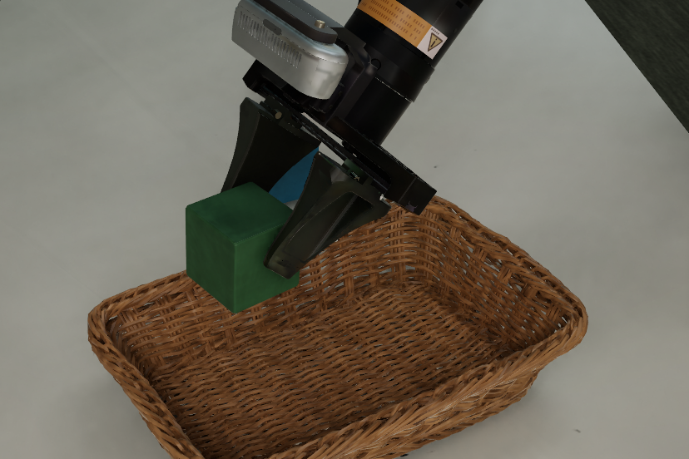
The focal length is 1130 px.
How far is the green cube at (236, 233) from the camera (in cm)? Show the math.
Real size: about 6.9 cm
Edge pixels: (221, 193), (262, 301)
Apparent size = sqrt((262 - 221)^2 + (301 - 193)^2) = 116 px
Distance = focal length * real size / apparent size = 1130 * 6.9 / 116 = 67.2 cm
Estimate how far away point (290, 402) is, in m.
0.754
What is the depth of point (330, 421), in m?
0.739
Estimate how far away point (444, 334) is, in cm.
80.9
